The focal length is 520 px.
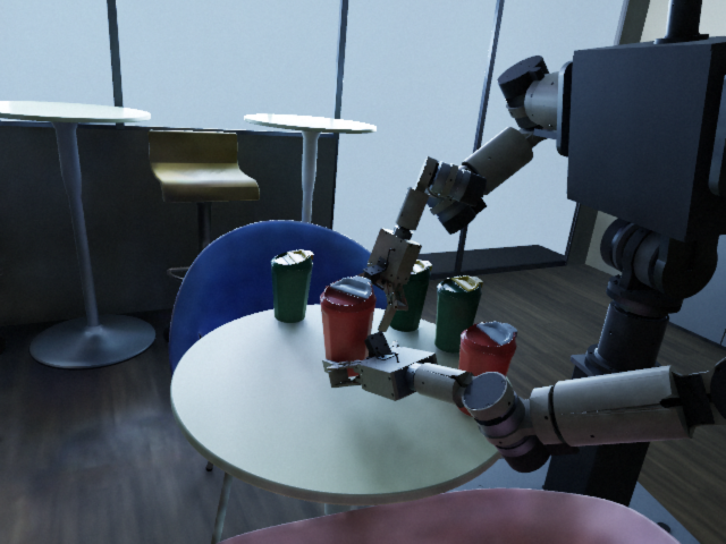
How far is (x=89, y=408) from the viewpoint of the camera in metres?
1.863

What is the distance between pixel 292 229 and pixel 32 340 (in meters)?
1.503

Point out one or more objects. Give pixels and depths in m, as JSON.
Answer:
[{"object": "bar stool", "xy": [204, 169], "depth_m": 2.322}, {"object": "green tumbler", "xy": [295, 298], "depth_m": 1.087}]

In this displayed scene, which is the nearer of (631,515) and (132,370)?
(631,515)

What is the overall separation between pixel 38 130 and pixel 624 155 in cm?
224.3

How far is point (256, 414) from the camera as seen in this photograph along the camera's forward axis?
808mm

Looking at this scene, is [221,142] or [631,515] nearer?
[631,515]

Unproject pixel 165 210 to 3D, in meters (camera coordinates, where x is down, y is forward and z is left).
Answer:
(-0.296, 2.501, 0.947)

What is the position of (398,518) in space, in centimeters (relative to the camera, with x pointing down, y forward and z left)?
(45.6, 96.5, -6.6)

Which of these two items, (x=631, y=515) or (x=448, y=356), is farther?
(x=448, y=356)

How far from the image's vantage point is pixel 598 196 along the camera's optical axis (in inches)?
36.04

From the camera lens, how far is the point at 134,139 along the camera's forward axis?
2.337m

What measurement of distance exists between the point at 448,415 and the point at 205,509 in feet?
3.186

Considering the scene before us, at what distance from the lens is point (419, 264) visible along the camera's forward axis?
44.06 inches

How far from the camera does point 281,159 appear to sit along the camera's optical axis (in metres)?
2.673

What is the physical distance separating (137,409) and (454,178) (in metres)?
1.509

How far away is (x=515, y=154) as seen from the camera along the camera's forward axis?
1188 mm

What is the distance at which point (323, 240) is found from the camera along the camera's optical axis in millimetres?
1487
